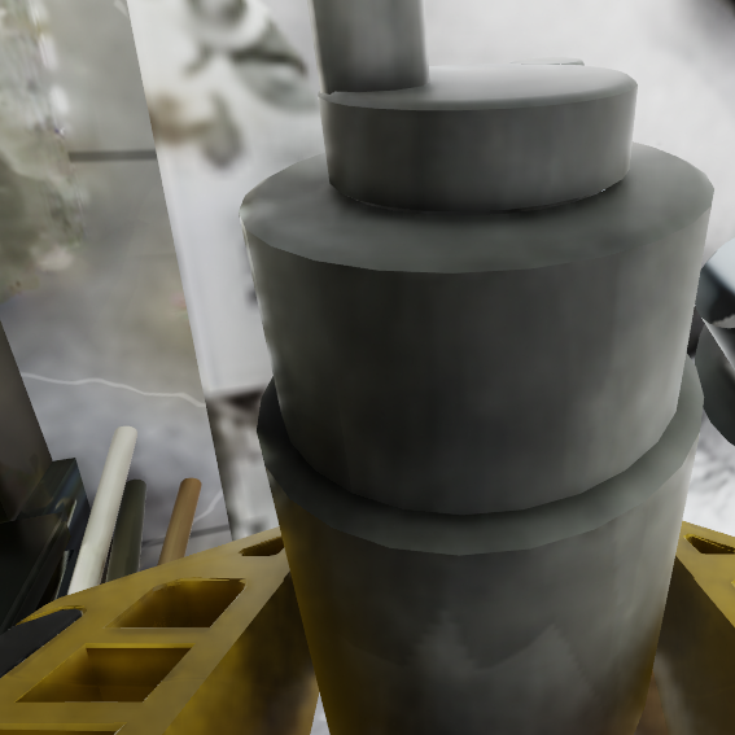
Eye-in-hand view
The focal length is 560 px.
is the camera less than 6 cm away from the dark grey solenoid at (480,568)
Yes.
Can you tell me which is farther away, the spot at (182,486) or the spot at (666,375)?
The spot at (182,486).
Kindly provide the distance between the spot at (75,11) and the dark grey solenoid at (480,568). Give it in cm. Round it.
Approx. 57 cm.
